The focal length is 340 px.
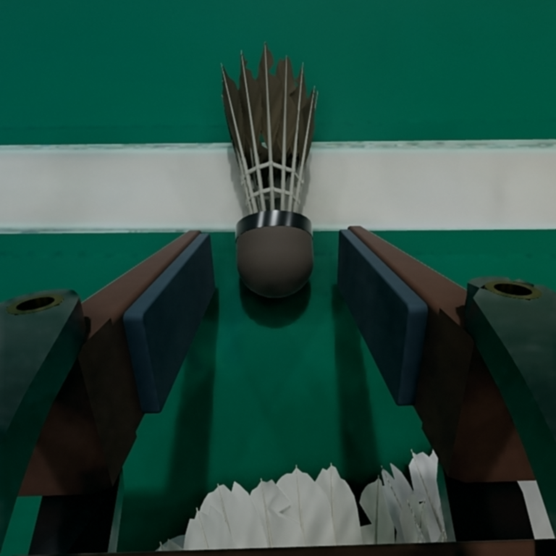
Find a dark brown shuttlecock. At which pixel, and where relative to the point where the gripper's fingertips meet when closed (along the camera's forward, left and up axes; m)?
(288, 114), offset (0.004, -0.004, 0.050)

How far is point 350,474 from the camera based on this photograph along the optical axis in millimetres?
102

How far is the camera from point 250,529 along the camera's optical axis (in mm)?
90

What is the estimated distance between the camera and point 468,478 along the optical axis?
0.151 feet

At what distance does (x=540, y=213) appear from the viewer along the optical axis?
132 millimetres

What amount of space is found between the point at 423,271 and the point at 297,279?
46 millimetres

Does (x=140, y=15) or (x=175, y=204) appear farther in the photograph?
(x=140, y=15)

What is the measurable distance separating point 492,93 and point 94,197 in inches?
7.18

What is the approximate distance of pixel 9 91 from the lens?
158 mm

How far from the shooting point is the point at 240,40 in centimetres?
16.9

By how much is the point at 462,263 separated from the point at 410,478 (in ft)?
0.25

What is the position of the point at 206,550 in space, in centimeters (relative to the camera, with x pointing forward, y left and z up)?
(1.9, 0.4, -1.6)

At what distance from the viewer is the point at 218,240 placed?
0.13 m

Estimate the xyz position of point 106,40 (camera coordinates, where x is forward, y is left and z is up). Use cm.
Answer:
(17.0, 8.7, 12.0)

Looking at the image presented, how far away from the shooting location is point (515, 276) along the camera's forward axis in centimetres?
12.4

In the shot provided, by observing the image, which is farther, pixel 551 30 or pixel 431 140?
pixel 551 30

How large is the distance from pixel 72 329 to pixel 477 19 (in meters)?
0.23
